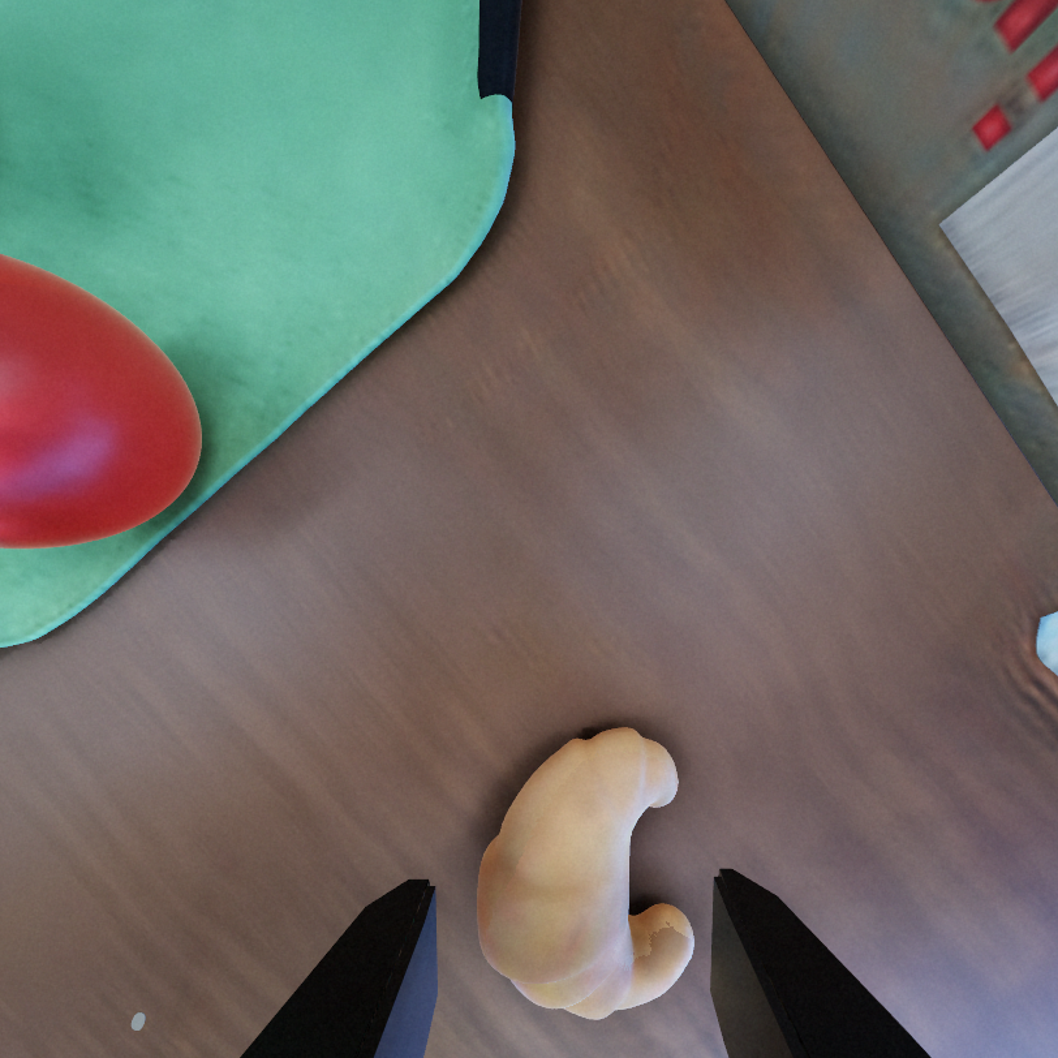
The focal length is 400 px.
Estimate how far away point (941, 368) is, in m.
0.097
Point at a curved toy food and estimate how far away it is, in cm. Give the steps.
Pixel: (588, 949)
Opposite edges: (566, 742), (594, 1020)
Apparent size = sqrt((594 - 566)^2 + (1020 - 742)^2) = 279 px
Actual size ≈ 5.7 cm
Distance from the camera = focal length * actual size / apparent size = 400 * 5.7 / 279 = 8.2 cm
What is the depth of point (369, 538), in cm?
9.6
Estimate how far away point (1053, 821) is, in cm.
10.6
